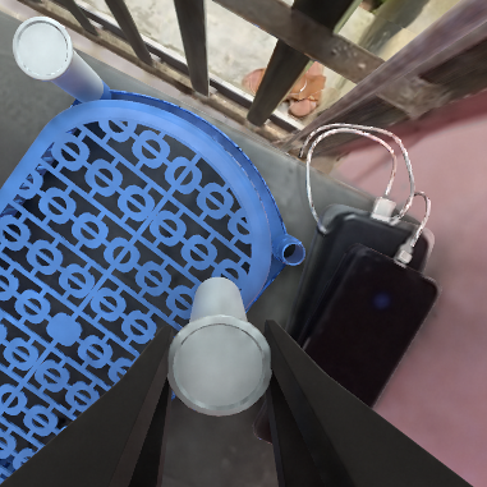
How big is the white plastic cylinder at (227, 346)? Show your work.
Actual span ≈ 3.7 cm
Endpoints: (196, 411), (245, 311)
Apparent span = √((245 − 196)² + (411 − 311)²) = 111 px
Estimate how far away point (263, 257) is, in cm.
22.4
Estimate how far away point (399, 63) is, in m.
0.27
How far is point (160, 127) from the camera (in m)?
0.21
